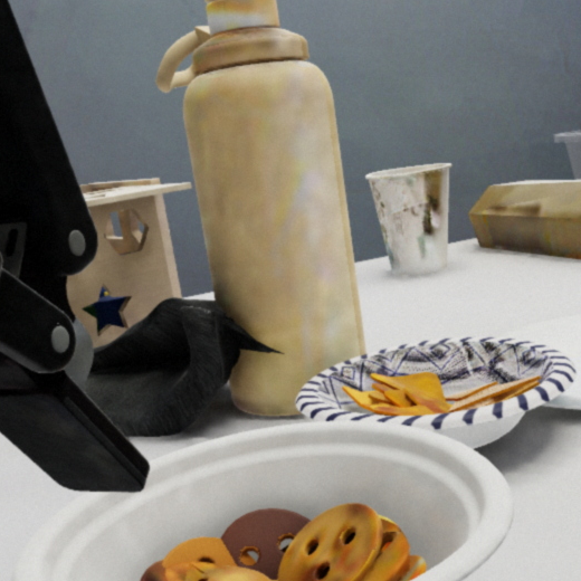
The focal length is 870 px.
Depth of the point at (x=505, y=194) from the viewer in cm?
=> 97.4 centimeters
Compare the black cloth at pixel (x=199, y=345) with the point at (x=388, y=222): which one is closer to the camera?
=> the black cloth at pixel (x=199, y=345)
Which has the larger depth value, the point at (x=201, y=447) or the point at (x=201, y=181)?
=> the point at (x=201, y=181)
hey which is further back, the tan water bottle at pixel (x=302, y=218) or the point at (x=111, y=76)
=> the point at (x=111, y=76)
Compare the point at (x=400, y=498) with the point at (x=572, y=466): which one is closer to the camera?
=> the point at (x=400, y=498)
Straight-line distance, the point at (x=388, y=222) to the black cloth at pixel (x=199, y=345) in cm?
=> 45.5 centimeters
